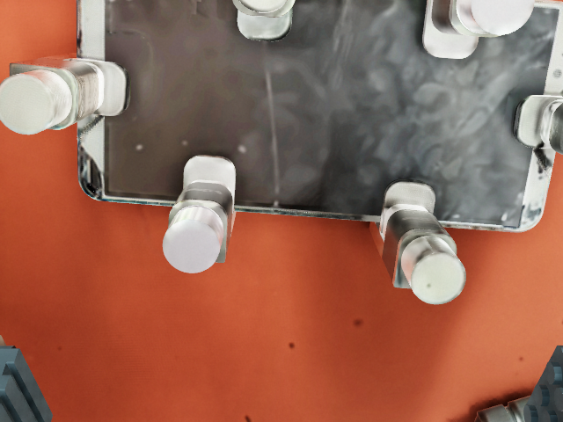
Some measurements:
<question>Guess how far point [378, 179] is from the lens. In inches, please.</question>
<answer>I'd estimate 8.5 inches.</answer>
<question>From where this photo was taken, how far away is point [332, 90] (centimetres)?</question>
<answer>It's 20.7 centimetres away.</answer>
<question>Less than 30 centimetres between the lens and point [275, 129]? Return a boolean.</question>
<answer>True</answer>
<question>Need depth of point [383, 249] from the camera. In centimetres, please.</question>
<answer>20.7 centimetres or so.</answer>
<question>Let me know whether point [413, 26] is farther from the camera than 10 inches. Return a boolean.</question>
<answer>False</answer>
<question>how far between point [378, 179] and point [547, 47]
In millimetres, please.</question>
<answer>Somewhere around 67 millimetres.</answer>
